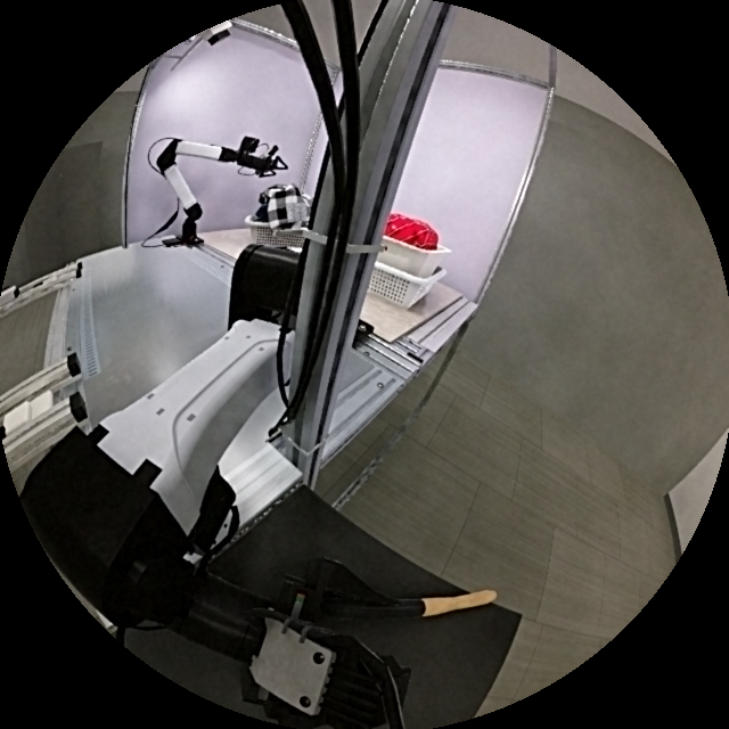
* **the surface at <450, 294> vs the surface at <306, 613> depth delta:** 875 millimeters
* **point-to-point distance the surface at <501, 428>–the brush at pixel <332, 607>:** 1759 millimeters
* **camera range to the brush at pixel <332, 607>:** 135 millimeters
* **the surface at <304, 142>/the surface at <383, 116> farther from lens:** the surface at <304, 142>
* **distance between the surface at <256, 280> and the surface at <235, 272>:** 25 millimeters
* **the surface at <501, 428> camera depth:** 1570 millimeters
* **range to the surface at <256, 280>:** 207 millimeters
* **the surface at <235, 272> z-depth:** 205 millimeters
